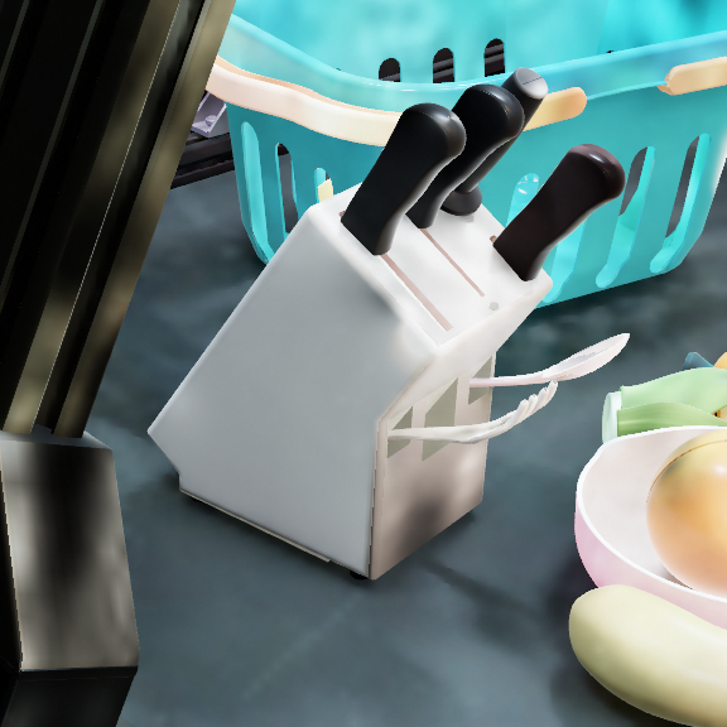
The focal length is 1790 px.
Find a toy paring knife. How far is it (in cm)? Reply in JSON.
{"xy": [558, 207], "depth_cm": 57.6}
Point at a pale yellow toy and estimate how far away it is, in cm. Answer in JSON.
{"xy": [668, 649], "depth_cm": 54.5}
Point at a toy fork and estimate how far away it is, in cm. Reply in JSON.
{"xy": [420, 433], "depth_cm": 58.8}
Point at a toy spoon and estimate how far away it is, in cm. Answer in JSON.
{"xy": [590, 355], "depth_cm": 62.0}
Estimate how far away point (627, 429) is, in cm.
67.3
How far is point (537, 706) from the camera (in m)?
0.568
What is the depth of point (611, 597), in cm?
56.6
